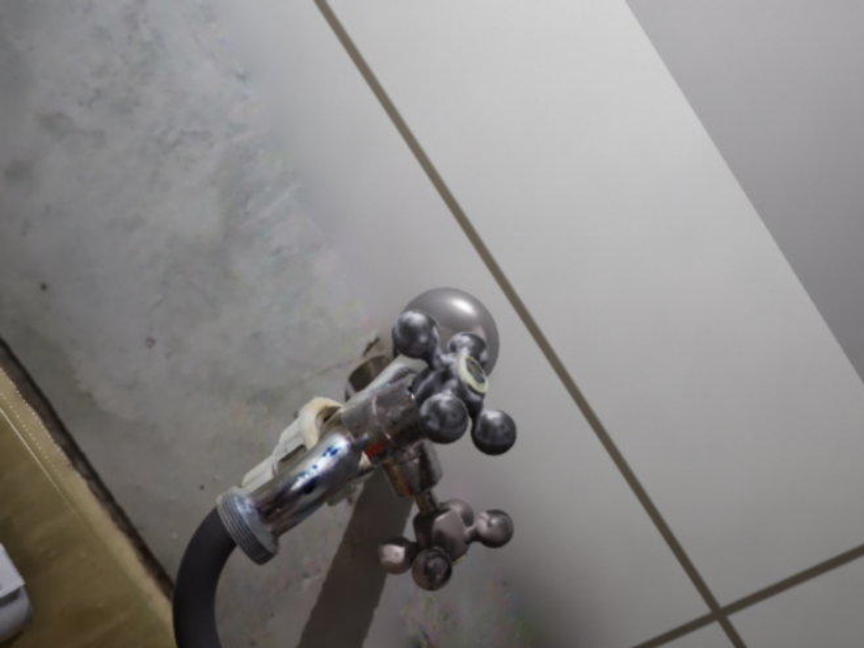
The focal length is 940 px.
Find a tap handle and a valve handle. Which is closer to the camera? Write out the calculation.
Tap handle: at (443, 398), depth ≈ 29.2 cm
Valve handle: at (432, 548), depth ≈ 36.0 cm
Depths: 29.2 < 36.0
Closer to the camera: tap handle
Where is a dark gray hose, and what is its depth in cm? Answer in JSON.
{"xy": [188, 590], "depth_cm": 39.8}
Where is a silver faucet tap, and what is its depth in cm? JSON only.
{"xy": [272, 508], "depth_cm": 29.7}
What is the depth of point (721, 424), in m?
0.41
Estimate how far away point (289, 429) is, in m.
0.37
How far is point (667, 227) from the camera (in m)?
0.40
